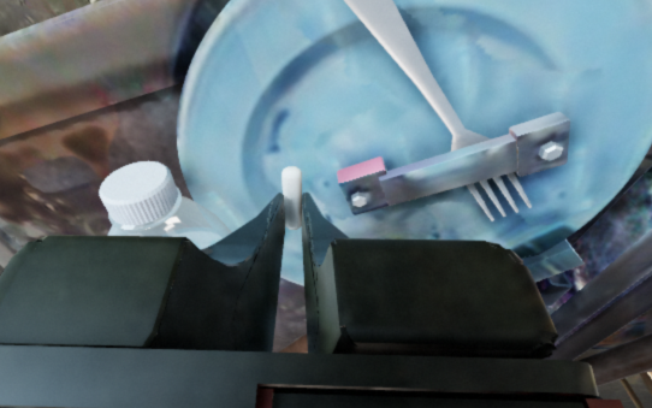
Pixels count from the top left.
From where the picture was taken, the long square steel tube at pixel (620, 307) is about two hundred twenty-six millimetres away.
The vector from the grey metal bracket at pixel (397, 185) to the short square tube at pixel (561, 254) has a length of one hundred ten millimetres.
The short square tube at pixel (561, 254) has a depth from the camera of two hundred one millimetres.
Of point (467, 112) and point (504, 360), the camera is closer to point (504, 360).
